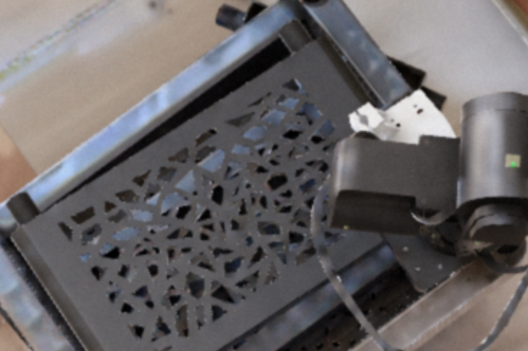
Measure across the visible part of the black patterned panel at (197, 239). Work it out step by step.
Actual size ≈ 23.6 cm
Edges: (69, 325), (326, 153)
Size in the image = √((326 - 69)² + (325 - 153)²) = 309 px
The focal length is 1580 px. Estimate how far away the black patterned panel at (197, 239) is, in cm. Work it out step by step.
Depth = focal length × actual size / size in the image = 1580 × 23.6 / 309 = 120.7 cm
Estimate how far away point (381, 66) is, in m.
1.240
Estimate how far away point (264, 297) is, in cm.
120.0
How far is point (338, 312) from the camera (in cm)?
129.1
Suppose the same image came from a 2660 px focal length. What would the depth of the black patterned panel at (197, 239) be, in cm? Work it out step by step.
Depth = focal length × actual size / size in the image = 2660 × 23.6 / 309 = 203.2 cm
